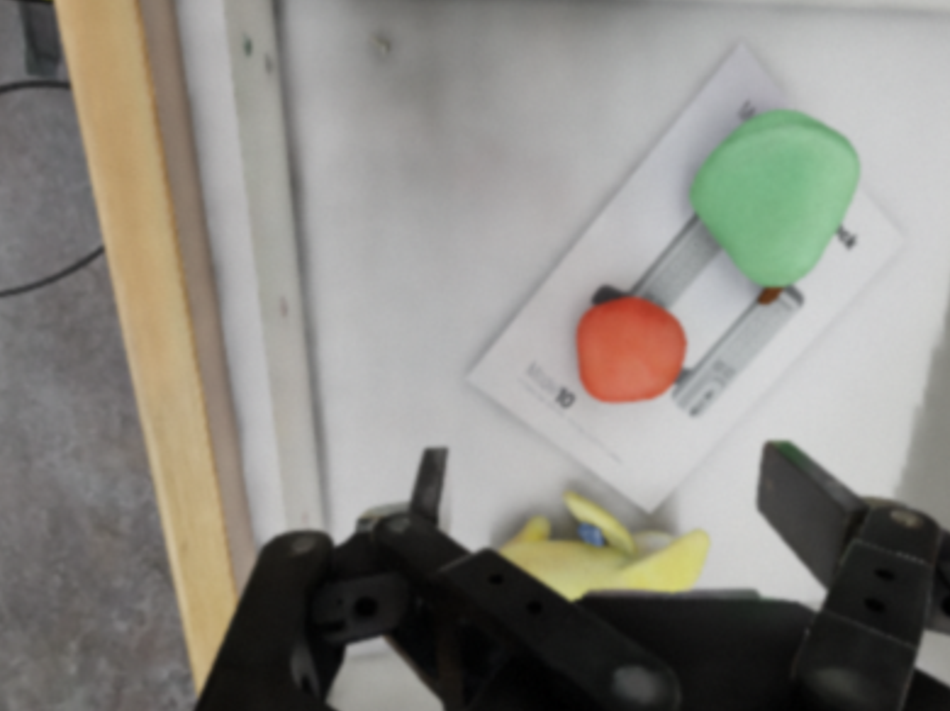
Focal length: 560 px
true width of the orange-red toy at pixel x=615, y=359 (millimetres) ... 51
